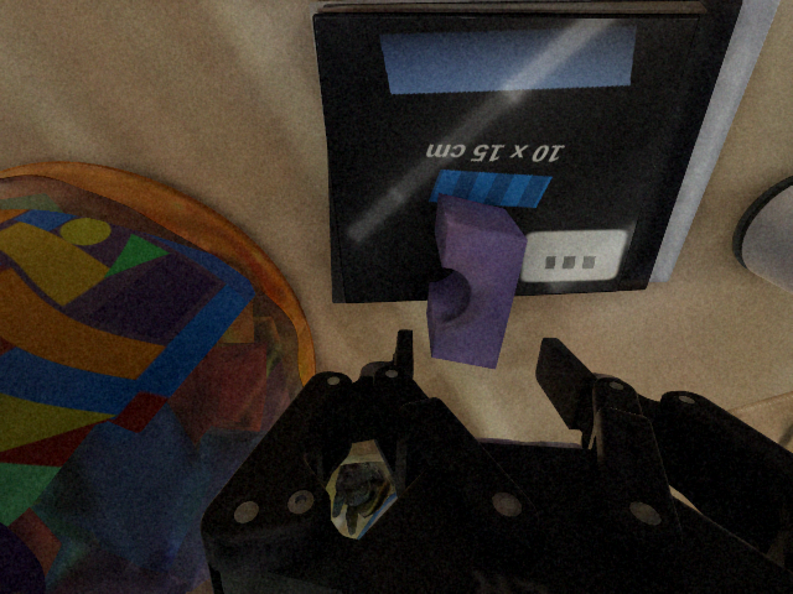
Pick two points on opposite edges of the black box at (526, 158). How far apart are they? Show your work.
True size: about 15.6 cm
Edge pixels: (328, 158), (656, 158)
Apparent size = 656 - 328 = 328 px
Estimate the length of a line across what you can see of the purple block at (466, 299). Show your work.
True size: about 7.7 cm
Edge pixels: (455, 361), (485, 204)
Apparent size = sqrt((485 - 455)^2 + (361 - 204)^2) = 160 px
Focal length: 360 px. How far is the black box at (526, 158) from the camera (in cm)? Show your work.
Distance from the camera = focal length * true size / apparent size = 360 * 15.6 / 328 = 17.1 cm
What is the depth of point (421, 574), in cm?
6.0
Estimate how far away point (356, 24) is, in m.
0.139
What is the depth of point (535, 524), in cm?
6.4
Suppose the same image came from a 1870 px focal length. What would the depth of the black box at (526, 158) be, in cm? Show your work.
Distance from the camera = focal length * true size / apparent size = 1870 * 15.6 / 328 = 88.9 cm
